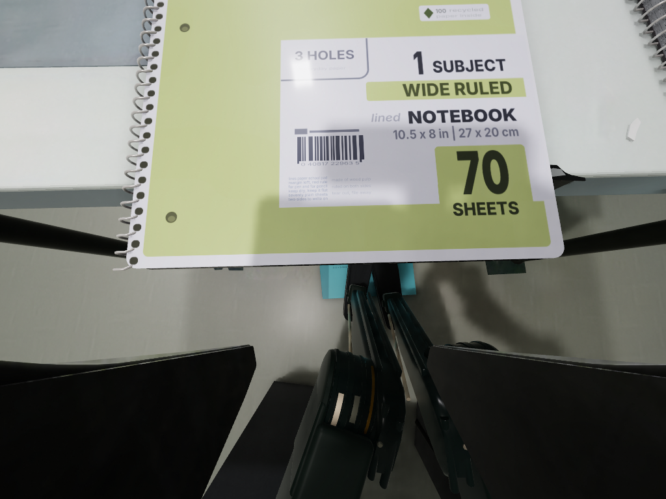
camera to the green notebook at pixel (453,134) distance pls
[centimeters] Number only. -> 11.3
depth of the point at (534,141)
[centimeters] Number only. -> 11.2
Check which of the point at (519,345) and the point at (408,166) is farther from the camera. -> point at (519,345)
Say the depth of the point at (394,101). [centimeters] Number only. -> 11.6
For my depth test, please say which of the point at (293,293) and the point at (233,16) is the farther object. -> point at (293,293)
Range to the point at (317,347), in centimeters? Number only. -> 80.7
